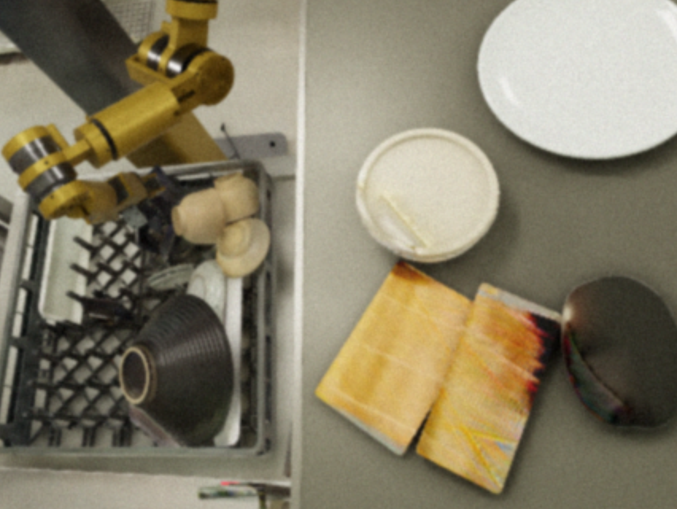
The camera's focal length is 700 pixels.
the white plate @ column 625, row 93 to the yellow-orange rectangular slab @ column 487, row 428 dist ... 34.0 cm
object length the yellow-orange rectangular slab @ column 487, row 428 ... 15.6 cm
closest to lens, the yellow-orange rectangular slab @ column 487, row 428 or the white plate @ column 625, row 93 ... The yellow-orange rectangular slab
